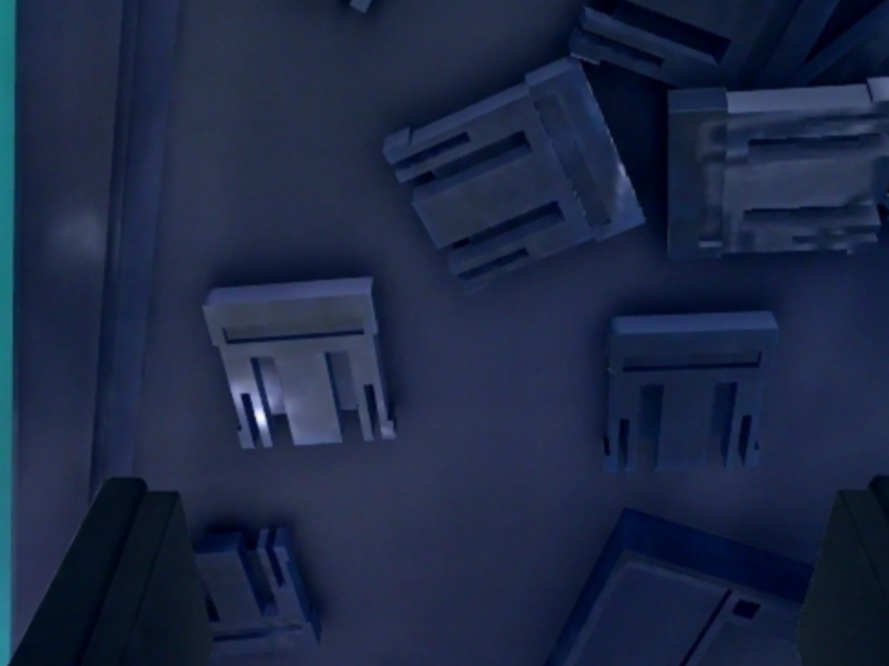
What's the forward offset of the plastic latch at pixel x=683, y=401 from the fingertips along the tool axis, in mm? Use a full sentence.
Projected onto the approach axis, the distance from the fingertips to the plastic latch at pixel x=683, y=401 comes to 22 mm.
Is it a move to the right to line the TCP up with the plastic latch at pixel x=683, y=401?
Yes
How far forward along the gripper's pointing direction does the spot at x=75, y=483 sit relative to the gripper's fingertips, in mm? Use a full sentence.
In the pointing direction, the distance still to close between the jaws and the spot at x=75, y=483 is 15 mm.
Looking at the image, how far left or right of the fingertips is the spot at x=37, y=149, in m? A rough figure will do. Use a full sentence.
Measured left/right from the fingertips, the spot at x=37, y=149 sits 0.04 m left.
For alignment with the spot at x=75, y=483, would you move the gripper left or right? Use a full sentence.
Aligning the TCP with the spot at x=75, y=483 requires a shift to the left.
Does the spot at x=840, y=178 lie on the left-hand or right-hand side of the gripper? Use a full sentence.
Measured against the claw, the spot at x=840, y=178 lies right.
